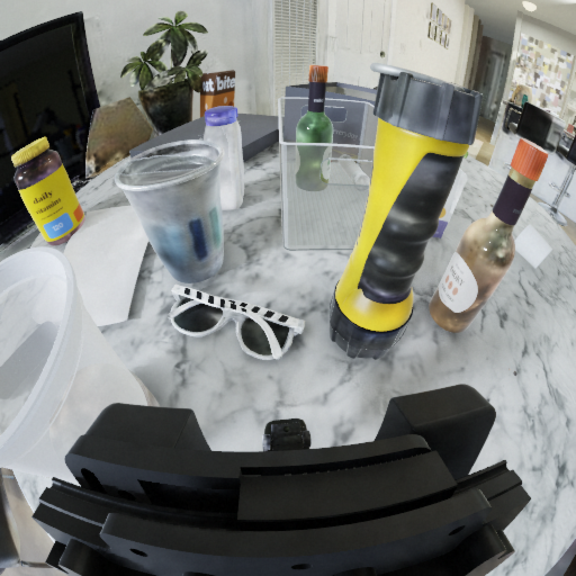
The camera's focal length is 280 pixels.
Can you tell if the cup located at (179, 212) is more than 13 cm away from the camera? Yep
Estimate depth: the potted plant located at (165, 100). About 64.2 cm from the camera.
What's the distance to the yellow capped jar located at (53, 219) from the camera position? The yellow capped jar located at (53, 219) sits about 29.7 cm away.
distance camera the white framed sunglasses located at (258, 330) Close to 23.8 cm.
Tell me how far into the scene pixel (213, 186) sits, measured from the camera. Around 21.3 cm.
